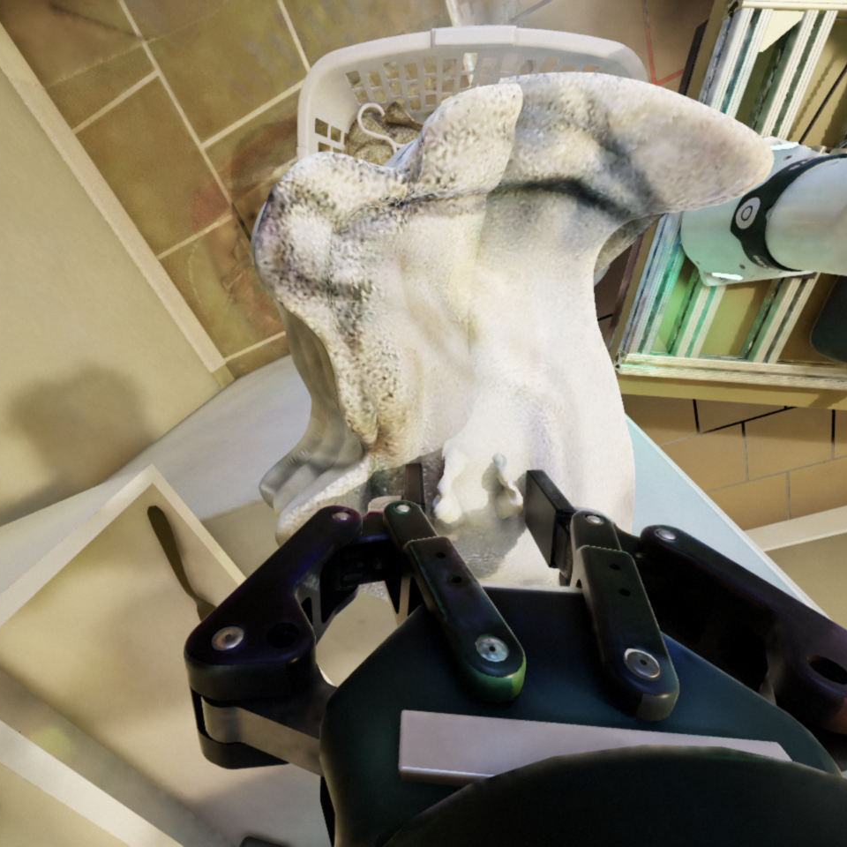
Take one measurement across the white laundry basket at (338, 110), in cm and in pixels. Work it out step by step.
Real span ≈ 49.9 cm
Edges: (297, 110), (605, 39)
Span in pixels = √((605 − 297)² + (110 − 39)²) = 316 px
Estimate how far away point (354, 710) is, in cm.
6.6
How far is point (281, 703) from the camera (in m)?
0.07
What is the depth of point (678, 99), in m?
0.13
